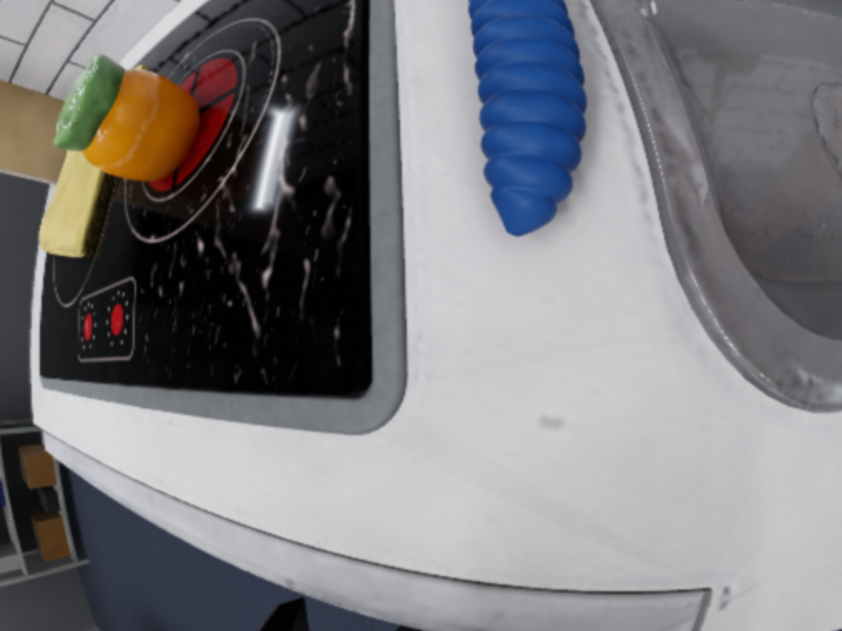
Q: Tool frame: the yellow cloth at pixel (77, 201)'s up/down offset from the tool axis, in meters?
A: Up 0.168 m.
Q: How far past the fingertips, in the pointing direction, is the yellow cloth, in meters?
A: Roughly 0.062 m.
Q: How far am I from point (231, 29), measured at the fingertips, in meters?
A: Roughly 0.225 m.
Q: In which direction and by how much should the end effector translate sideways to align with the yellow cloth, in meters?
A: Left 0.168 m.
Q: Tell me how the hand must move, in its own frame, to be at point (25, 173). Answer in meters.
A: Left 0.276 m, then up 0.220 m, then forward 0.096 m.
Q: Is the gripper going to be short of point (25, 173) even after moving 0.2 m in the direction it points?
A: No.
